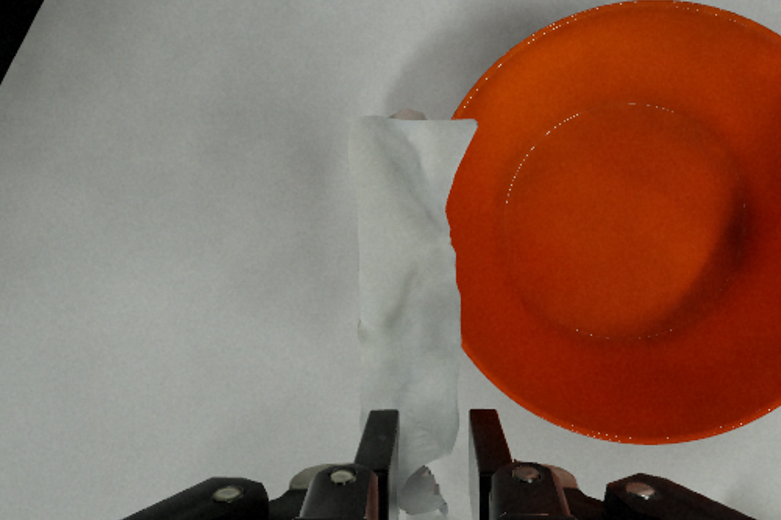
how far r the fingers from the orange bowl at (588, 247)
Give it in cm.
About 18.8 cm
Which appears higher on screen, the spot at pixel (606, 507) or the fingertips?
The fingertips
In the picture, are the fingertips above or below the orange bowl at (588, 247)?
Below
